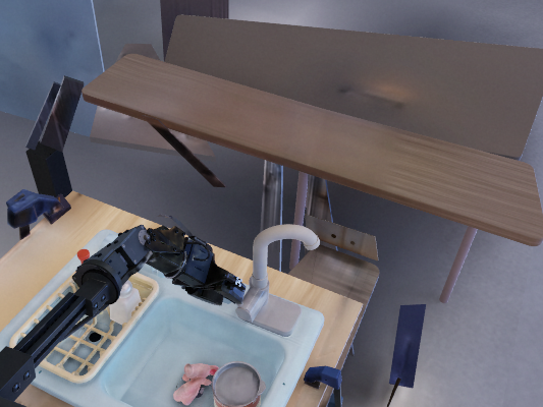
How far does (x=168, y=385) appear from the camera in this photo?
839mm

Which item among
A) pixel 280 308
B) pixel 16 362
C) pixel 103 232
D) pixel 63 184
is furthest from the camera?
pixel 63 184

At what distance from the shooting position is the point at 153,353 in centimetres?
87.4

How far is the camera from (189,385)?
819mm

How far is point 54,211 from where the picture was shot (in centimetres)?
107.8

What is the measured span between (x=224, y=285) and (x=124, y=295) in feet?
0.55

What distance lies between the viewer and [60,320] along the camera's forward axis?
0.57 meters

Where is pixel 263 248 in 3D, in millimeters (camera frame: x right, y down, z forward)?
(-11, 59, 780)

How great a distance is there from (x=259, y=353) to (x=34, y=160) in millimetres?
1053

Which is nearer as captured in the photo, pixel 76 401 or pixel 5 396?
pixel 5 396

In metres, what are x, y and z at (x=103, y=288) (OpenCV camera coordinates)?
(-0.172, 0.087, 0.614)

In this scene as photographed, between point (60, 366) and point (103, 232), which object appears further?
point (103, 232)

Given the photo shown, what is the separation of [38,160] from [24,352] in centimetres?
119.1

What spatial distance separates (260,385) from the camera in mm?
782

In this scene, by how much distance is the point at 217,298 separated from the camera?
2.647 ft

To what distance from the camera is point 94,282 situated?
0.62 meters

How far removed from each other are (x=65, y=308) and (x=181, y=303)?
0.996 feet
